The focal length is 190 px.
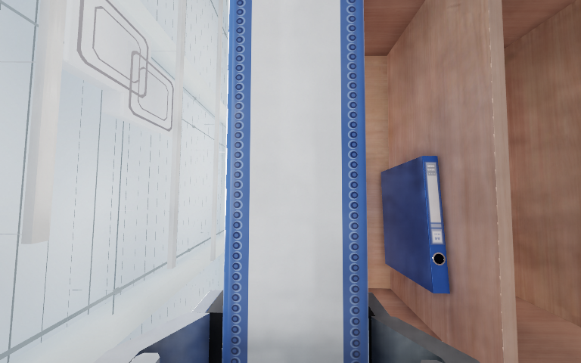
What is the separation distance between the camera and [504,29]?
606mm

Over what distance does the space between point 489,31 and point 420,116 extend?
0.21 metres

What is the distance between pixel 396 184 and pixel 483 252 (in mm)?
259

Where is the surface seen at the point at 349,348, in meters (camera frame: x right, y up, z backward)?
(0.015, -0.041, -0.047)

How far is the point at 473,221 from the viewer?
37.0 cm

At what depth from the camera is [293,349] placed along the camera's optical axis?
0.05 m

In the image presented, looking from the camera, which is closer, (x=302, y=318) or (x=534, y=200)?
(x=302, y=318)

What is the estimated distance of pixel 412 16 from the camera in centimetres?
56.3

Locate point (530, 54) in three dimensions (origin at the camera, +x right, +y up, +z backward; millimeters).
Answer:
(769, 406, -608)

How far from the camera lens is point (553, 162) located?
0.55 metres

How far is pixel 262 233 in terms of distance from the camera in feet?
0.16

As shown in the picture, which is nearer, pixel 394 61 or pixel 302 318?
pixel 302 318

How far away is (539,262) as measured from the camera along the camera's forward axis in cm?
58.2

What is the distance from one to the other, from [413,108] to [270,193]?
0.67 metres

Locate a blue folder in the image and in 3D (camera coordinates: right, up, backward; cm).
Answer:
[415, 224], at (32.0, -10.9, -48.6)

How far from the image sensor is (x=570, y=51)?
52.1 centimetres

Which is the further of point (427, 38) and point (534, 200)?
point (534, 200)

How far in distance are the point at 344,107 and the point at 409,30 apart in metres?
0.78
